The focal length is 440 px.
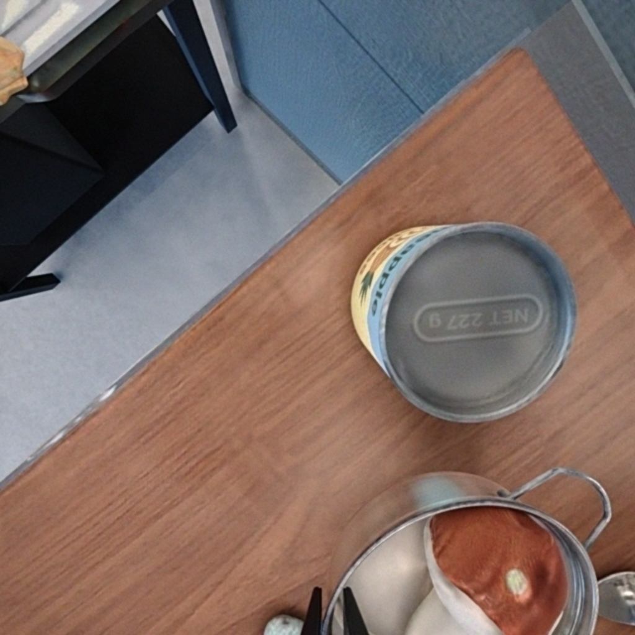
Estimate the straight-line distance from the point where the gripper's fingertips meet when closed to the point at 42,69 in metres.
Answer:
0.232

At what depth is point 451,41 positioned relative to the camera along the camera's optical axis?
267 mm

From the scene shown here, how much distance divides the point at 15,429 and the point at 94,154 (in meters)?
0.614

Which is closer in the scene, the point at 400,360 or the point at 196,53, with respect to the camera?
the point at 400,360

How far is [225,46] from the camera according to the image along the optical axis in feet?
2.128

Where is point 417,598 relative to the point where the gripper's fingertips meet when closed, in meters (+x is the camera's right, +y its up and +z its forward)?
(0.035, -0.011, 0.020)

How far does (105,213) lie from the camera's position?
849 mm

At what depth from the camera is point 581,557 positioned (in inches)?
5.90

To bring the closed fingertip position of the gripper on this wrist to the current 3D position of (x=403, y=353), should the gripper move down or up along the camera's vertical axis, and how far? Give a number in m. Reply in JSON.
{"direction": "up", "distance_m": 0.093}

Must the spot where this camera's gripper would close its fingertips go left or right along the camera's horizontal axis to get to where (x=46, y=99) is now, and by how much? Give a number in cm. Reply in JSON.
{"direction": "left", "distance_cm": 11.7}

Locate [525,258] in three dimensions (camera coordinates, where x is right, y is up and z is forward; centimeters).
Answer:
(6.9, 2.0, 14.5)

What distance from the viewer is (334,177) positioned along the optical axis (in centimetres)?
85.1

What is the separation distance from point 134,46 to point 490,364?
72.6 centimetres

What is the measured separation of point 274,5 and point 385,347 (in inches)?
16.30

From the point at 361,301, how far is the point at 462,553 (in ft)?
0.301

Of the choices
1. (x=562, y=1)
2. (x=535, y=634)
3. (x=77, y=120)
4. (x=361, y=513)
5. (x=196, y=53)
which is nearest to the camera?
(x=535, y=634)

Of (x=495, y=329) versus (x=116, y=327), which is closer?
(x=495, y=329)

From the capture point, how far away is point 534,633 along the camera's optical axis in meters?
0.130

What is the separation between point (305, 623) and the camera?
14.1 cm

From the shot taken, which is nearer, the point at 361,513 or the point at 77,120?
the point at 361,513

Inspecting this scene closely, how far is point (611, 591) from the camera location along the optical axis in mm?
233

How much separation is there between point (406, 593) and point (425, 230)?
14.7 centimetres

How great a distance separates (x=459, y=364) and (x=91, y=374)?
0.921 metres

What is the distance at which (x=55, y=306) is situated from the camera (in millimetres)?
873

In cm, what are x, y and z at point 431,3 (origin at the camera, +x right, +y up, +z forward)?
(6.6, 18.2, 25.3)

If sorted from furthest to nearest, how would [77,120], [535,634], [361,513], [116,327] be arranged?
[116,327] → [77,120] → [361,513] → [535,634]

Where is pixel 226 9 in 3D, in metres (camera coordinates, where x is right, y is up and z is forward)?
(-0.108, 0.367, 0.520)
